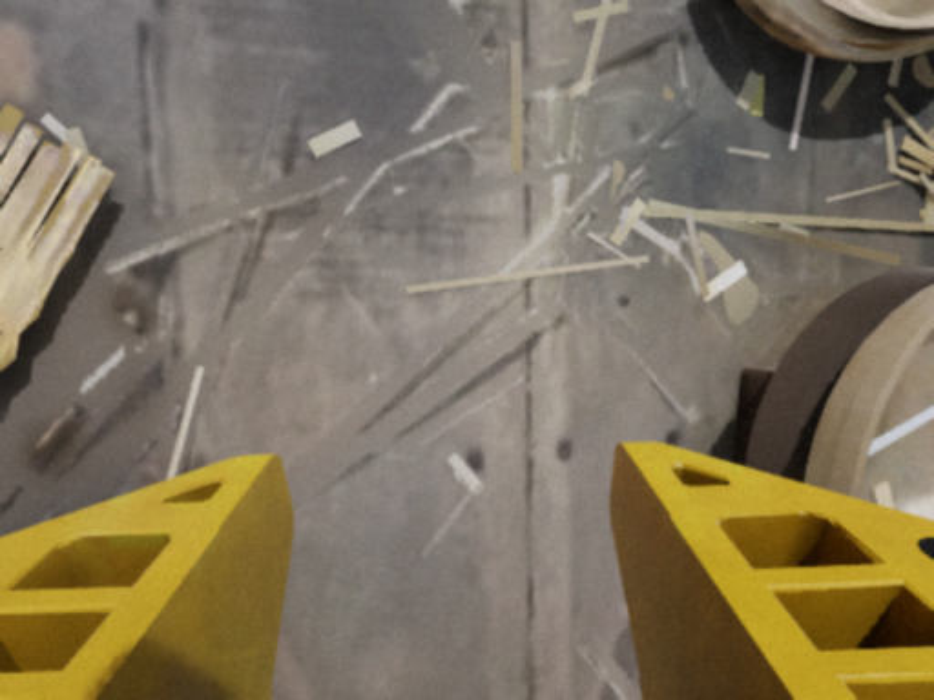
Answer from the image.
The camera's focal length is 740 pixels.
Find the left/right offset of the square bamboo mat at (48, 170) relative to the tips of the gripper.
Left 4.7 inches

can u tell if point (778, 412) is left or right of gripper
Right

Is point (898, 361) within a radius of 3 inches around the gripper fingertips? Reply YES or NO.
NO

Determine the left-right offset of point (852, 20) from the fingertips.
Right 5.9 inches

Along the gripper's pointing direction, how far is the fingertip plane from the square bamboo mat at (48, 170)?
5.8 inches

